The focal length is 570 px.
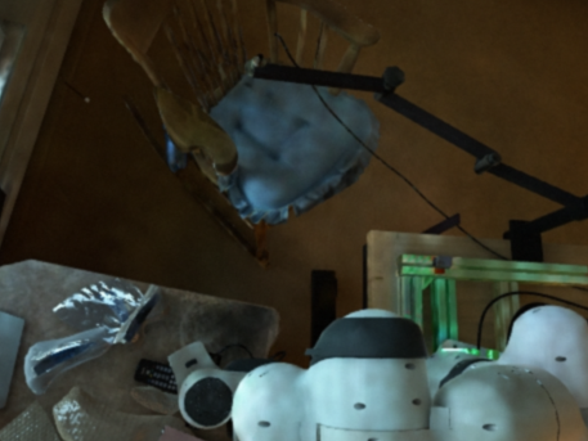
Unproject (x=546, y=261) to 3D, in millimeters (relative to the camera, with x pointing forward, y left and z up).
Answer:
(1240, -551, -90)

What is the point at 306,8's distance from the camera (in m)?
1.32

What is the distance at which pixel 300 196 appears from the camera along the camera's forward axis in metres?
1.45

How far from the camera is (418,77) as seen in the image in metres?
2.09

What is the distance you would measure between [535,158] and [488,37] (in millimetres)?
508

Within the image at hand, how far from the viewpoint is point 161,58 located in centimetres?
192.1

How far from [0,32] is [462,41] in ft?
5.21

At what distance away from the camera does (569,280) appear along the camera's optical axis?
1.19 m

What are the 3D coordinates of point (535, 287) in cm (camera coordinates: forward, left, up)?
(122.1, -51.9, -14.3)

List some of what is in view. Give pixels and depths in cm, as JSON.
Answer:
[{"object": "clear packet", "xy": [133, 340], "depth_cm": 114.3}, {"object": "clear wrapper", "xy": [119, 304], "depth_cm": 118.6}]

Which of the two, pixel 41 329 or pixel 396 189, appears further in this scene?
pixel 396 189

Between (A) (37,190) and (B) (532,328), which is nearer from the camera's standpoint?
(B) (532,328)

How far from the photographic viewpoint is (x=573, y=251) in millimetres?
1259

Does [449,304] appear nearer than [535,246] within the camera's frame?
Yes

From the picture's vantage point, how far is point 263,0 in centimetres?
203.9

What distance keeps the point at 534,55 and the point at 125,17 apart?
5.751 feet

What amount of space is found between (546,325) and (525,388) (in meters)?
0.20

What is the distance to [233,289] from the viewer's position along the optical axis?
5.901ft
